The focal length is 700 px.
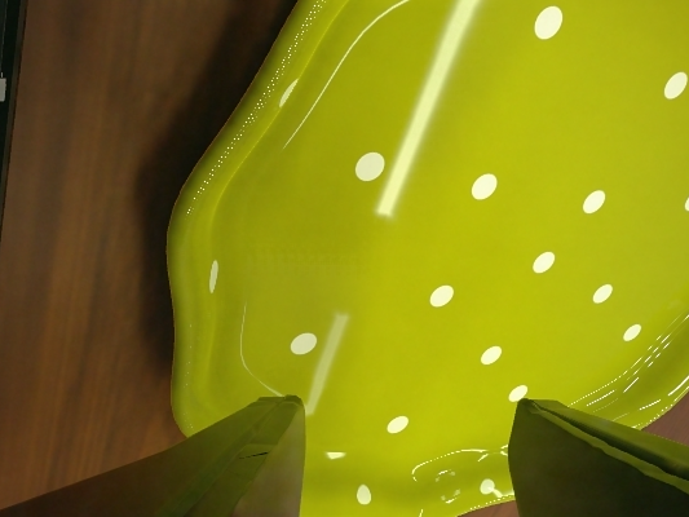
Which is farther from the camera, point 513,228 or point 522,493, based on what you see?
point 513,228

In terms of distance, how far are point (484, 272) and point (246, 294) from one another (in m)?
0.065

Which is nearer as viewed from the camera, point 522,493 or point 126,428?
point 522,493

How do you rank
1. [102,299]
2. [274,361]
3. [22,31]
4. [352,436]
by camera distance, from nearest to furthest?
[22,31], [102,299], [274,361], [352,436]

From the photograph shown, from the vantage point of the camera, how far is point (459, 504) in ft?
0.733

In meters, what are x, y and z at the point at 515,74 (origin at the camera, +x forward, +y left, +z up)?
(0.151, -0.037, 0.040)

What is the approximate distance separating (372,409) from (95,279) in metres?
0.087

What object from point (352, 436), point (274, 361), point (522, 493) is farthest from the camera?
point (352, 436)

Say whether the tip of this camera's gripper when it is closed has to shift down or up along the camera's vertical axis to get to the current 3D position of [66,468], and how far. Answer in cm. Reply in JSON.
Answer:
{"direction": "down", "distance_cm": 3.5}

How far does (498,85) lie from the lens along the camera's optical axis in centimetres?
15.1

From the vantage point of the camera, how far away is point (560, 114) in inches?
6.41

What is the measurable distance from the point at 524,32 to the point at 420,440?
0.411 feet

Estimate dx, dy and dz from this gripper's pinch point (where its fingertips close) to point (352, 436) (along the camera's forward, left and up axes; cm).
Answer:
(10.6, 0.6, -3.4)

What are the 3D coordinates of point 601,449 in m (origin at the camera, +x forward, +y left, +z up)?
(0.068, -0.025, -0.018)

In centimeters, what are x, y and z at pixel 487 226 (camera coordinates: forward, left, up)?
(17.4, -3.6, 0.8)

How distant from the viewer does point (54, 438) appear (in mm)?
168

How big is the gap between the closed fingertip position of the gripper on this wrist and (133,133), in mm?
74

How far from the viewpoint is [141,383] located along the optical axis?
168mm

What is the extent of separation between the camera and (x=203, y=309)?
0.458 ft

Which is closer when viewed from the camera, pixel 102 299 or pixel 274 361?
pixel 102 299

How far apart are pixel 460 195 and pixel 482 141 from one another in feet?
0.046

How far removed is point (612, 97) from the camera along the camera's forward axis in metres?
0.166

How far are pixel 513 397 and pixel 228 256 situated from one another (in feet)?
0.387

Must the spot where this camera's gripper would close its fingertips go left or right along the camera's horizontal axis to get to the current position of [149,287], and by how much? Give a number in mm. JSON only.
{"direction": "left", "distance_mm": 52}

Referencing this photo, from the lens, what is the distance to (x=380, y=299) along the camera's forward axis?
174mm

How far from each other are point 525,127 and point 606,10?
0.097 feet

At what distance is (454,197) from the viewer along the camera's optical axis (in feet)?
0.539
